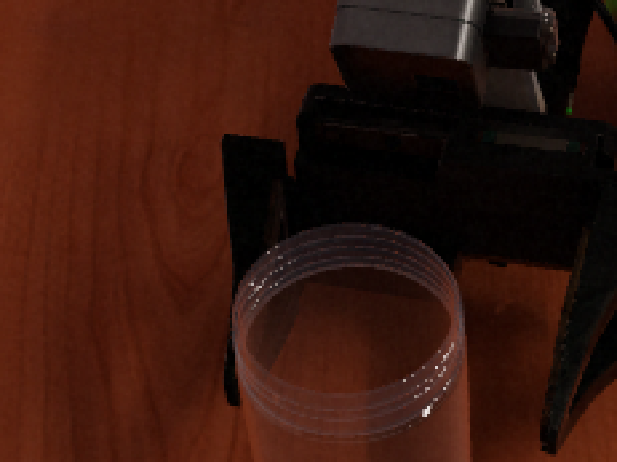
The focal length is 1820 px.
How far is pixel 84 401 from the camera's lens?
621 mm

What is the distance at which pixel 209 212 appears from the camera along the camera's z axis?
0.674 m

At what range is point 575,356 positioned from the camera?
523mm

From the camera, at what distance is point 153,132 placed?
0.704 m

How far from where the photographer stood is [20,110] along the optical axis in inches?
28.26

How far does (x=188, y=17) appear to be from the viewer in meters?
0.747
